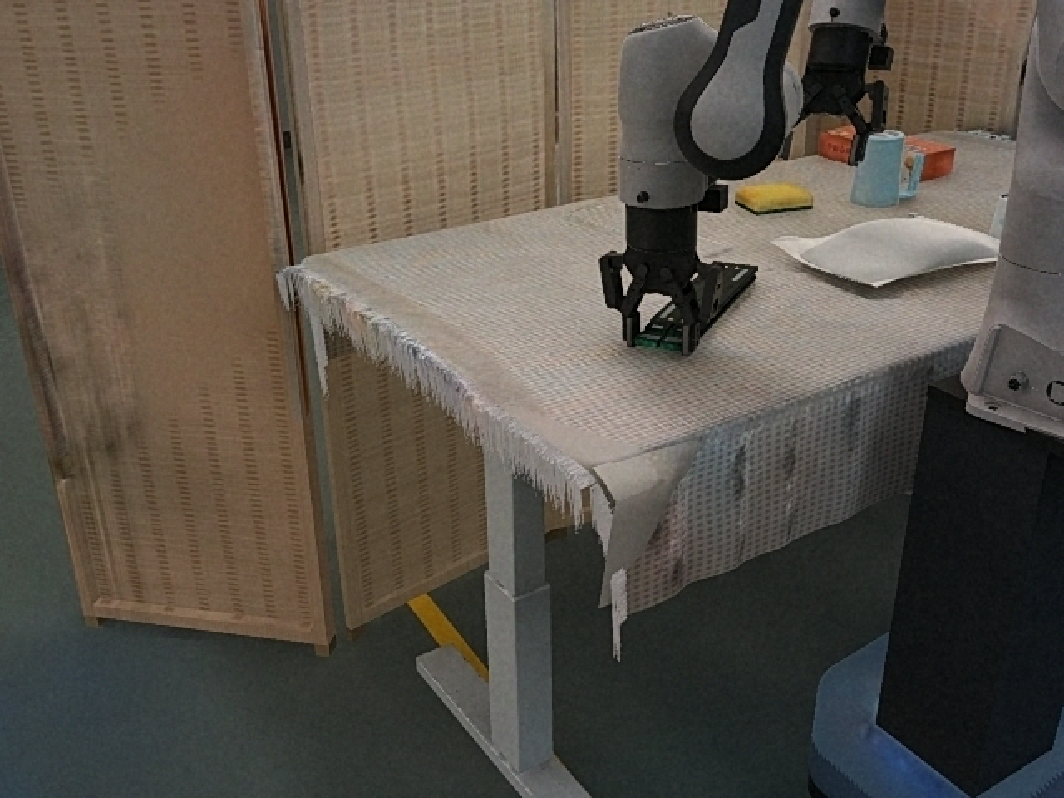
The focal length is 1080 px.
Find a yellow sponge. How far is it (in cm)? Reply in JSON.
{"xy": [762, 203], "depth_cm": 164.6}
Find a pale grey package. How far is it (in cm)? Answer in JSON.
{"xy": [865, 243], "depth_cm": 142.7}
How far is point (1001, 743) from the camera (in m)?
1.18
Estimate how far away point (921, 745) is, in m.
1.24
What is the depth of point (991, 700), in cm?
113.5
